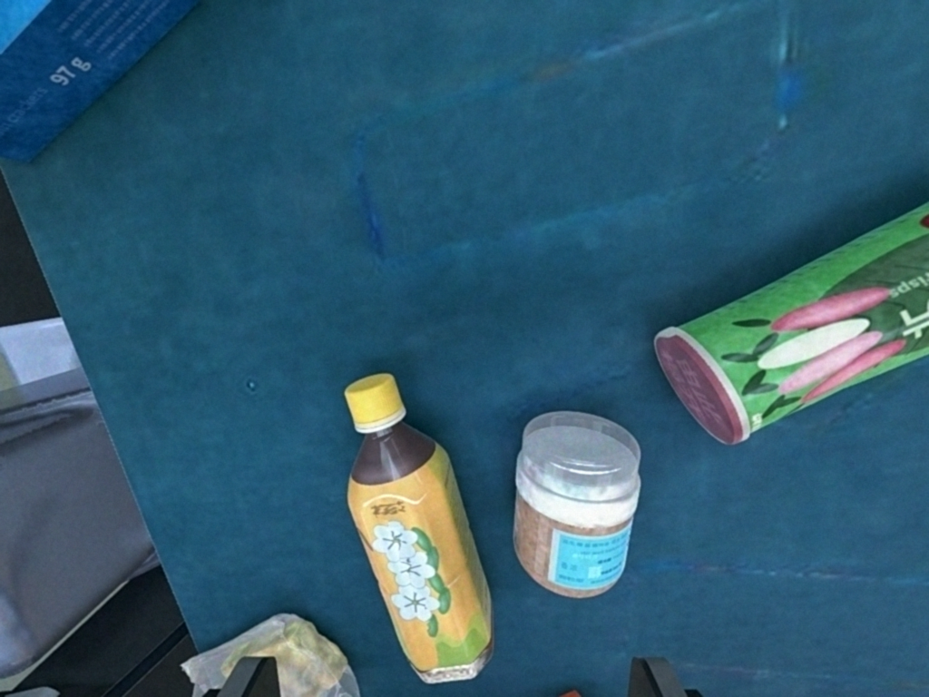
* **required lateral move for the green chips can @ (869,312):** right
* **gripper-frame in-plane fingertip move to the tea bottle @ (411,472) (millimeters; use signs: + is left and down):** [+28, +15]
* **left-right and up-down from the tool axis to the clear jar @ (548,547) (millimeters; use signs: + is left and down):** [-49, +53]
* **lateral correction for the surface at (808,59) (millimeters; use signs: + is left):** -182
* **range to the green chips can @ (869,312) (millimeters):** 167
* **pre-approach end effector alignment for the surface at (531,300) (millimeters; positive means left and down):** [-45, -79]
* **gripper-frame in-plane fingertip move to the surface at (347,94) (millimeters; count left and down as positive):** [+63, -195]
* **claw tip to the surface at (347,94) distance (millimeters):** 259
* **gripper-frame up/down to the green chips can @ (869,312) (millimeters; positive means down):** -79
